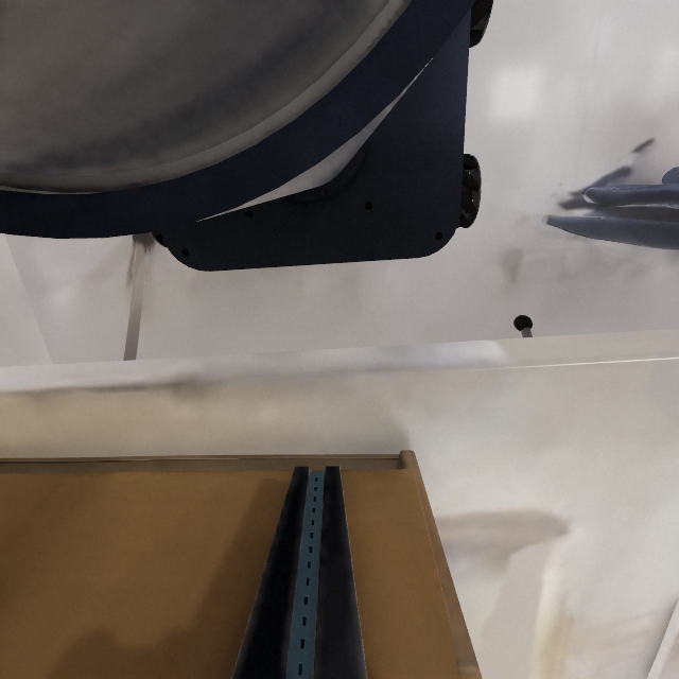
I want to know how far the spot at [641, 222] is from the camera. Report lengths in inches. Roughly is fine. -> Depth: 24 in.
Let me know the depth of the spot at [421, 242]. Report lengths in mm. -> It's roughly 629 mm from the lens.
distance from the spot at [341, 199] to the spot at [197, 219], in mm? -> It's about 574 mm.
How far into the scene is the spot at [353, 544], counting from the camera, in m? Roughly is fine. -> About 0.12 m.
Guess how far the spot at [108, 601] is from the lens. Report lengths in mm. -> It's roughly 107 mm from the lens.
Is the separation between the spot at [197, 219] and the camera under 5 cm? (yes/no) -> No
